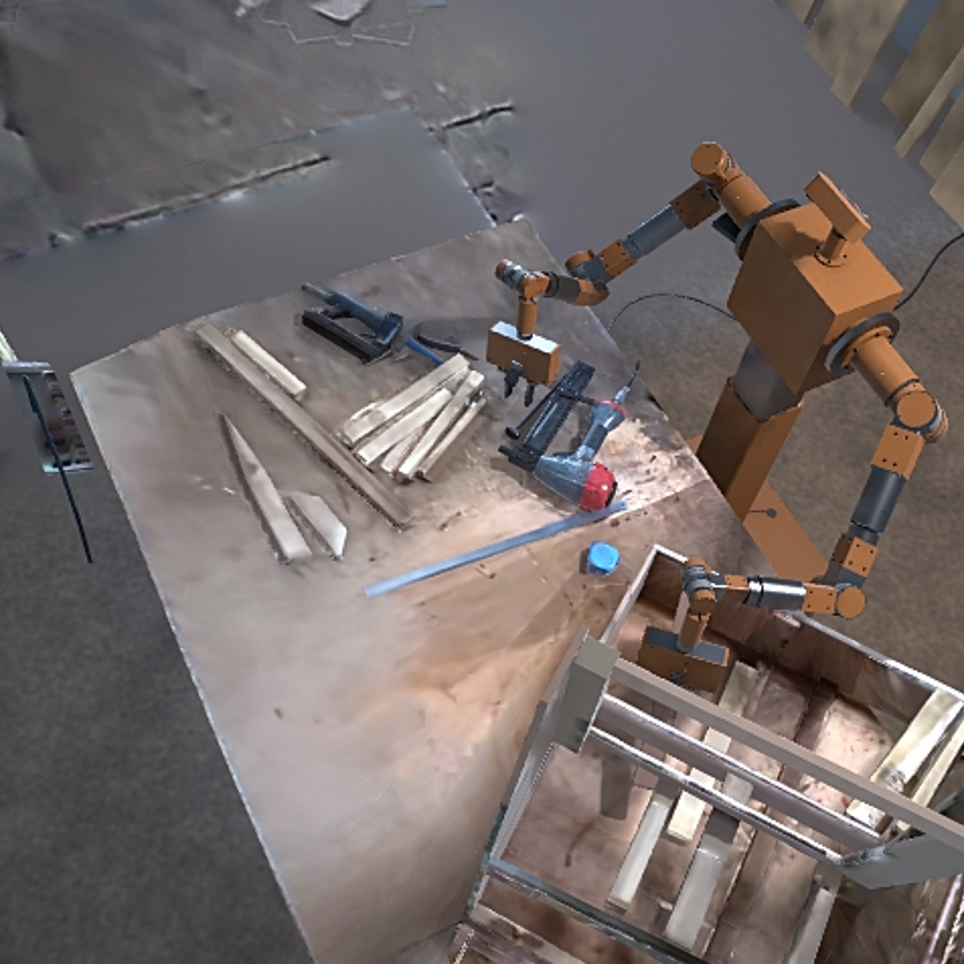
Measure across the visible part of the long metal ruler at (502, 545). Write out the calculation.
Real size ~ 61.1 cm
Edges: (366, 593), (625, 503)
Apparent size = sqrt((625 - 366)**2 + (593 - 503)**2) = 274 px
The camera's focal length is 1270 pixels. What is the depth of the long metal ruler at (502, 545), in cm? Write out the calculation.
Distance = focal length * real size / apparent size = 1270 * 61.1 / 274 = 283.2 cm
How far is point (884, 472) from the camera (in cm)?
237.9
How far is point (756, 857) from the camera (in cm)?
241.0
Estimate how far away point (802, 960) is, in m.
2.014
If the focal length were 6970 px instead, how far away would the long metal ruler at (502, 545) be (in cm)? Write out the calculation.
Distance = focal length * real size / apparent size = 6970 * 61.1 / 274 = 1554.3 cm
